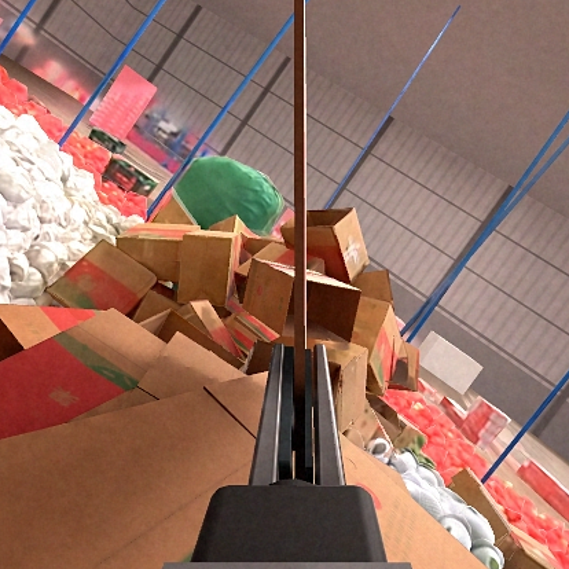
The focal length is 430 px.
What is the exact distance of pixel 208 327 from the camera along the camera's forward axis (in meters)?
1.476

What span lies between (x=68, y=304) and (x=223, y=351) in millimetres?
790

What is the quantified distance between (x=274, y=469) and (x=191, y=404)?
1.170 feet

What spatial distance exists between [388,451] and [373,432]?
0.339ft

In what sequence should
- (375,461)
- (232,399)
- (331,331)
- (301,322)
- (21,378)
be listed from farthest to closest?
(331,331), (375,461), (232,399), (21,378), (301,322)

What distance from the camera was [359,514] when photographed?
0.059 meters

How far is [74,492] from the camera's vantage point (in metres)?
0.280

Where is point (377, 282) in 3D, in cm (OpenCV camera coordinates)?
(45.1, -1.1, 206.1)

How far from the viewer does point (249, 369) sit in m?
1.522

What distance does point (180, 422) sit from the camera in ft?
1.339

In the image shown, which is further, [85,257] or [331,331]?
[85,257]

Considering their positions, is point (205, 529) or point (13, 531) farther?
point (13, 531)

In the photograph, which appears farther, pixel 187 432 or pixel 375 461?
pixel 375 461

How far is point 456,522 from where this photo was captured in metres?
1.551

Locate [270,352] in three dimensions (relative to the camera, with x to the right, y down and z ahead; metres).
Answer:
(-0.045, 0.224, 1.459)

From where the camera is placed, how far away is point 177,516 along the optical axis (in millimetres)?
310

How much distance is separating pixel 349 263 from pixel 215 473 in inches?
65.69

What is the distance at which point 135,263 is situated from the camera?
186.3 cm

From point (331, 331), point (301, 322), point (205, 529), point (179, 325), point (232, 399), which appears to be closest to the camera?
point (205, 529)

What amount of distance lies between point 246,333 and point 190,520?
1762 mm

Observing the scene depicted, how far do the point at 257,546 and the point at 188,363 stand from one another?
0.516 metres

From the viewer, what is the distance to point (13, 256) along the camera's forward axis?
5.485ft

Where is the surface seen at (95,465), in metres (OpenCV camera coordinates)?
(-0.126, 0.121, 0.308)
